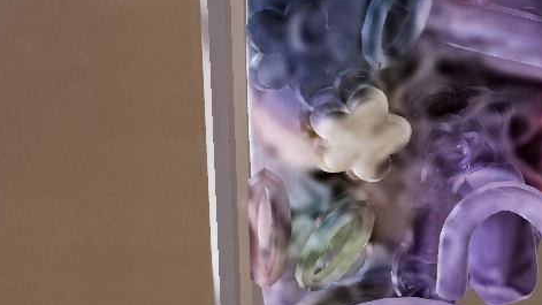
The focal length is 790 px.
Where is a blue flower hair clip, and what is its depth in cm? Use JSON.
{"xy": [303, 58], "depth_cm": 15.0}
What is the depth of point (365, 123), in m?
0.145
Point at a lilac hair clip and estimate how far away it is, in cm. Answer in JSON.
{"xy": [510, 27], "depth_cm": 15.2}
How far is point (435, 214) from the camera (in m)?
0.158
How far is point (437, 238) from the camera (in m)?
0.161
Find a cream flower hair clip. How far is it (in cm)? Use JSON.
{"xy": [349, 137], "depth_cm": 14.5}
